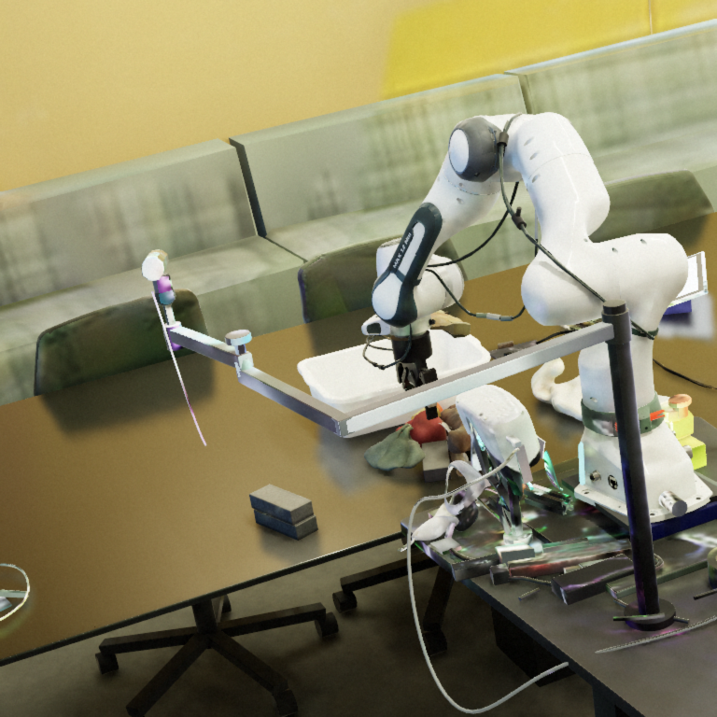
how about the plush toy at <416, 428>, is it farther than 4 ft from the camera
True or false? True.
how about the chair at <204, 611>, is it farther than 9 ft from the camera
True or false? True.
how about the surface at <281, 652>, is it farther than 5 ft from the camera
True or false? True.
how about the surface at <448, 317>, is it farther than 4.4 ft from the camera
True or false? True.
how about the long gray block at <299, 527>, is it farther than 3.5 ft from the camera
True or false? True.
